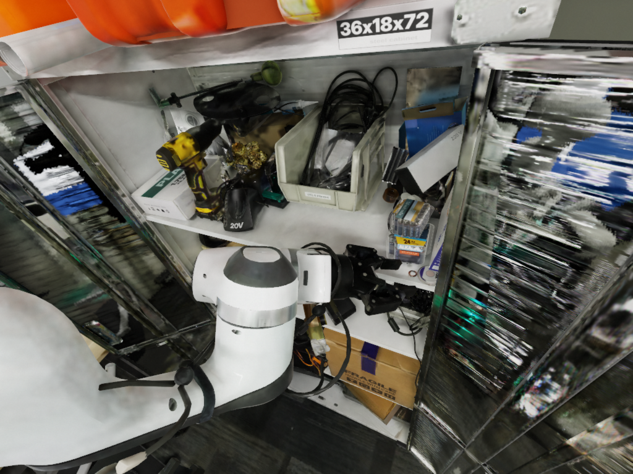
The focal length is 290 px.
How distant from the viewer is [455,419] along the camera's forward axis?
29.13 inches

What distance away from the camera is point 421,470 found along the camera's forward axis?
1.405 m

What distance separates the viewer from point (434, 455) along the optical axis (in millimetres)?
1074

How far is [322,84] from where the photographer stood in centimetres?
78.1

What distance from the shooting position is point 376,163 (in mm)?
774

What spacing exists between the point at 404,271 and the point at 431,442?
2.653ft

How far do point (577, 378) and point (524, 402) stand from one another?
0.140 m

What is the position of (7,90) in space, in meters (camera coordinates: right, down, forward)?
(-0.619, -0.294, 0.584)

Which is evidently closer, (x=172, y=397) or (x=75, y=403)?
(x=75, y=403)

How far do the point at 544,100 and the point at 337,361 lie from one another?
985 mm

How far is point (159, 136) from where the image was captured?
90.3cm

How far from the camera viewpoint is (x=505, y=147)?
0.919 feet

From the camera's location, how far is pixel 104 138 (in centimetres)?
77.1

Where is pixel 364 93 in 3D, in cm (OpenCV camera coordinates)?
(12.1, -36.4, 73.9)

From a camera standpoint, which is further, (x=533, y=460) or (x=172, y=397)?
(x=533, y=460)

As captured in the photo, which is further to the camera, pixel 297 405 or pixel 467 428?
pixel 297 405

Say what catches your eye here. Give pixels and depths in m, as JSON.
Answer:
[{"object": "small battery pack", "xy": [416, 218], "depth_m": 0.539}, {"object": "grey plastic bin", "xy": [287, 162], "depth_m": 0.703}, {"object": "coiled black cables", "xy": [370, 116], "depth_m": 0.726}, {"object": "black charger", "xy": [237, 212], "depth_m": 0.761}]

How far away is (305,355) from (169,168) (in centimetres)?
84.3
